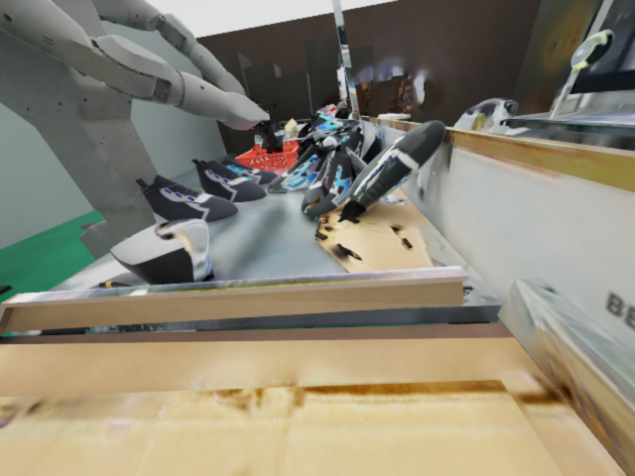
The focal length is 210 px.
Input: What's the depth to the dark shoe near (322, 186)? A rough figure will do.
Output: ~53 cm
Input: which is nearer, the point at (551, 402) or the red plastic basket near (291, 158)
Output: The point at (551, 402)
Input: the depth at the point at (82, 235)? A rough figure will do.
Output: ~87 cm
Input: the camera and the point at (409, 338) less than 40 cm apart?
Output: Yes
